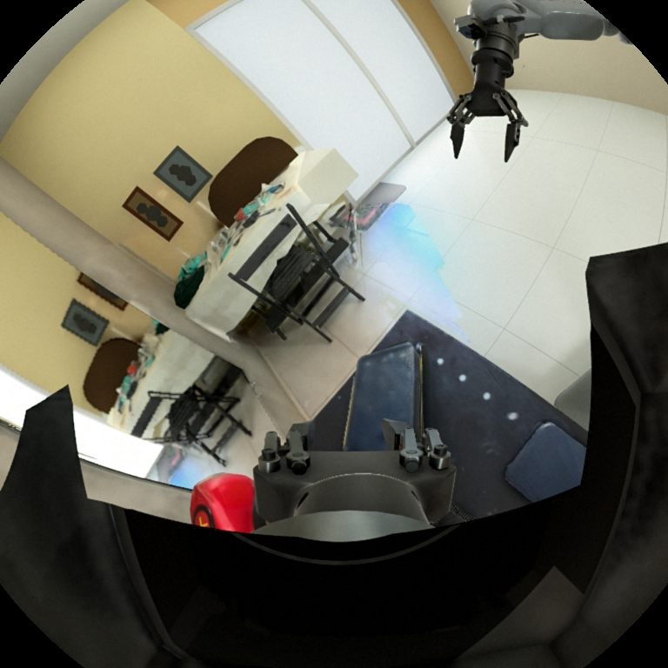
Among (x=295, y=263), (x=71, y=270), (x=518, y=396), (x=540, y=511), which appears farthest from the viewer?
(x=295, y=263)

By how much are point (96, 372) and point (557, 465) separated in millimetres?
1002

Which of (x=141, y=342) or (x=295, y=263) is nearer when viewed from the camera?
(x=141, y=342)

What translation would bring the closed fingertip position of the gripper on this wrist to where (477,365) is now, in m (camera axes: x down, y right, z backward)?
(-0.035, 0.167, -0.095)

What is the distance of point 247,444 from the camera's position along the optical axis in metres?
0.976

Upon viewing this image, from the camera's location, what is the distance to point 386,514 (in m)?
0.047

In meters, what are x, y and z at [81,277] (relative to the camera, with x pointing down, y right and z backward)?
(-0.251, -1.115, -0.905)

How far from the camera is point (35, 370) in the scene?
41.9 centimetres

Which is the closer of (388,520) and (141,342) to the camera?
(388,520)

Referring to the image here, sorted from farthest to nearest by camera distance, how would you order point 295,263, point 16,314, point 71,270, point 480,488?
1. point 295,263
2. point 71,270
3. point 16,314
4. point 480,488

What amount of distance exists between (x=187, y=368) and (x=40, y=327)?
0.660 meters

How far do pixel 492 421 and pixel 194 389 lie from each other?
104.4cm

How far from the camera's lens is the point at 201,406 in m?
0.958

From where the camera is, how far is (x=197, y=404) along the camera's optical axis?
95.4 cm

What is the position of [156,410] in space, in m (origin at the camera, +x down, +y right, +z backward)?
(0.231, -0.537, -0.738)

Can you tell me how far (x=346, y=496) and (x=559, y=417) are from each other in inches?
11.51

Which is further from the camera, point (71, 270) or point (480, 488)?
point (71, 270)

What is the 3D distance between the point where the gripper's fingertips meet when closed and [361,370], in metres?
0.152

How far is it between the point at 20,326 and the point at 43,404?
938mm

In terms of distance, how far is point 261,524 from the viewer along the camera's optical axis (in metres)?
0.322

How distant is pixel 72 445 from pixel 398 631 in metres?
0.024

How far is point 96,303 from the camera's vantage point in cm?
88.0

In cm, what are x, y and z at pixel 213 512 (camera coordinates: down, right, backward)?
(24.3, -16.4, -31.4)

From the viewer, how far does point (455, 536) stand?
13mm

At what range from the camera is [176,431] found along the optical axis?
2.390 ft

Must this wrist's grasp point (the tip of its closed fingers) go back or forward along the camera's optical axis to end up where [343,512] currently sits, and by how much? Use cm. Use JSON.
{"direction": "back", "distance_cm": 18.4}

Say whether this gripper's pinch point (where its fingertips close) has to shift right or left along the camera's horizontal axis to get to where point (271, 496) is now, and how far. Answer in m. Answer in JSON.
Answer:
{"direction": "left", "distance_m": 0.038}
